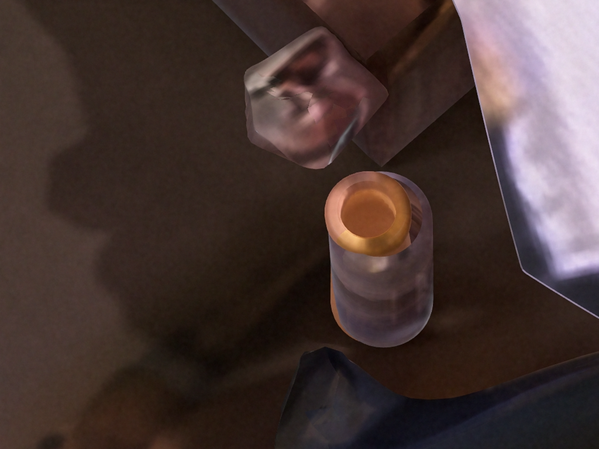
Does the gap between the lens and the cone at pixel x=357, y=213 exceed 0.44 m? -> no
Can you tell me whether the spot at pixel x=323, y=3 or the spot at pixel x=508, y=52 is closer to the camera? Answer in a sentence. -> It's the spot at pixel x=508, y=52.
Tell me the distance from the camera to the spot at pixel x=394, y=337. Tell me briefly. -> 0.342 m from the camera.
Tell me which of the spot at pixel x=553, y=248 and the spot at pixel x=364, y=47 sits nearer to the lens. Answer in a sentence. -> The closer one is the spot at pixel x=553, y=248.
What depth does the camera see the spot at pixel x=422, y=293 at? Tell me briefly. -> About 0.309 m.
